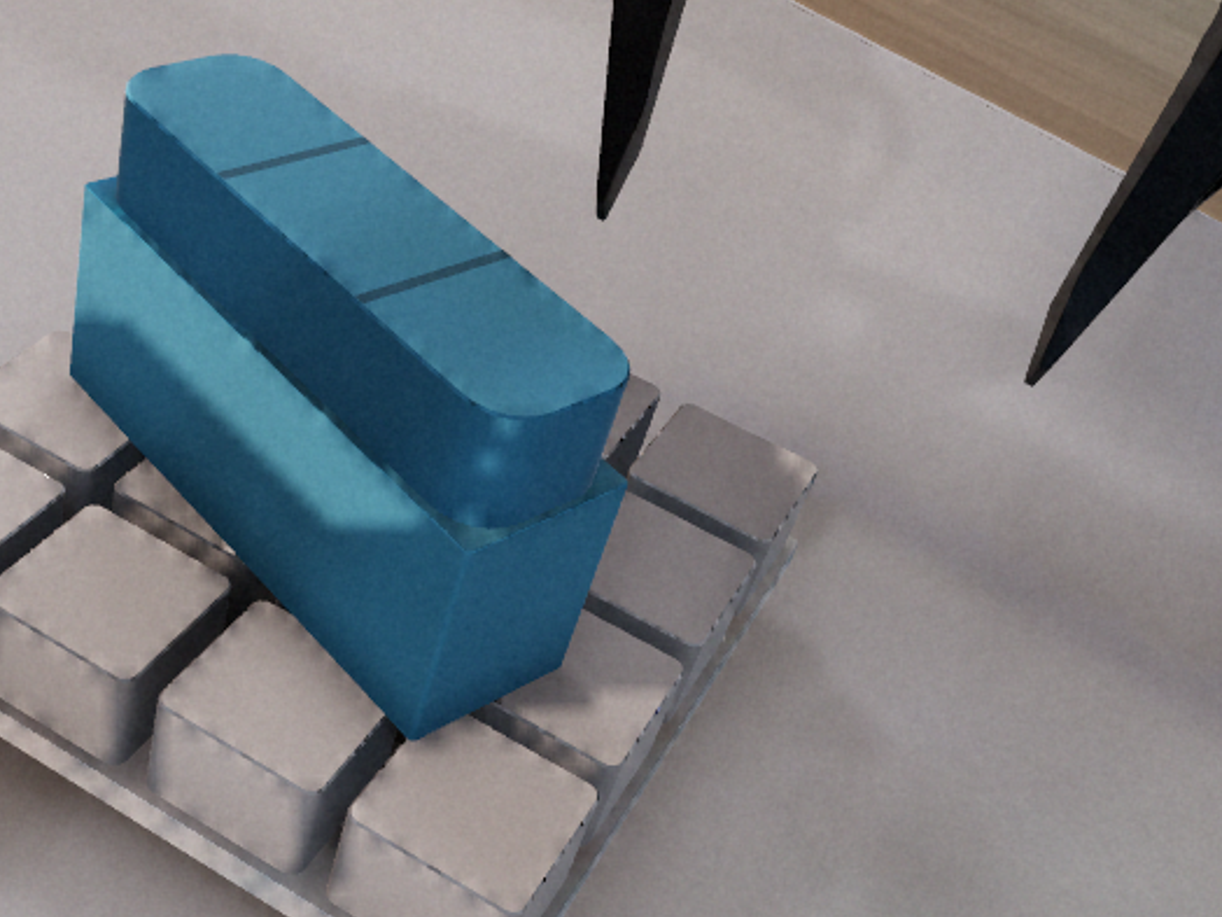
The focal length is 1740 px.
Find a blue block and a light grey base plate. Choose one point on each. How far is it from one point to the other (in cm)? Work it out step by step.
Blue block: at (371, 414), depth ≈ 23.4 cm
Light grey base plate: at (57, 619), depth ≈ 25.5 cm
Gap in the image plane ≈ 5.4 cm
Depth gap = 25.5 - 23.4 = 2.1 cm
Distance = sqrt(gap in the image plane^2 + depth gap^2) = sqrt(5.4^2 + 2.1^2) = 5.8 cm
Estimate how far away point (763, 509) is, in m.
0.305
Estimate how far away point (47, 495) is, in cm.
27.4
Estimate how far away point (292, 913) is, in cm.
25.2
